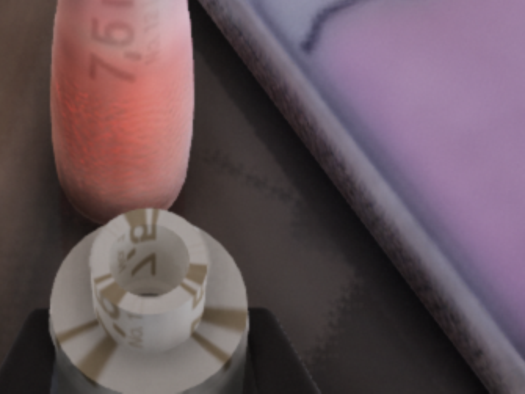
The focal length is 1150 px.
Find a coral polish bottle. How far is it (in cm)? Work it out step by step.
Location: (115, 8)
Endpoints: (53, 27), (191, 27)
Size in the image = 191 - 53 = 138 px
Actual size ≈ 1.9 cm
Distance from the camera = focal length × actual size / size in the image = 1150 × 1.9 / 138 = 15.8 cm
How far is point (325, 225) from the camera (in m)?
0.19
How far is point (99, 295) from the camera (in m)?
0.11
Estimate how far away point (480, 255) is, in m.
0.19
